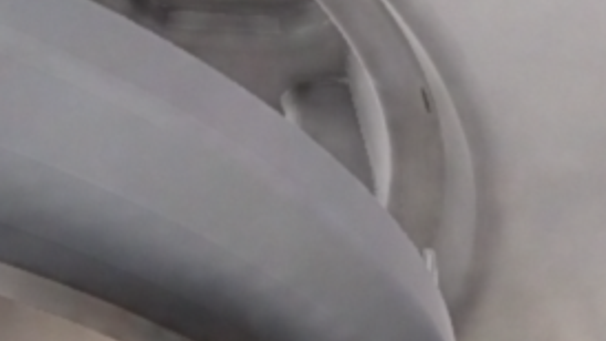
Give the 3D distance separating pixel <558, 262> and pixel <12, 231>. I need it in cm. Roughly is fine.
14 cm
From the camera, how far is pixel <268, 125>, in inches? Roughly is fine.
The depth is 4 in.
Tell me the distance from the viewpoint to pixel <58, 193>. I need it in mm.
Estimated at 73 mm.
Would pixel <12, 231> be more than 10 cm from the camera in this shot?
no
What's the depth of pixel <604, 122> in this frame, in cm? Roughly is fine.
Somewhere near 14 cm.
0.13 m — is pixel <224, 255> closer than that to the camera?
yes
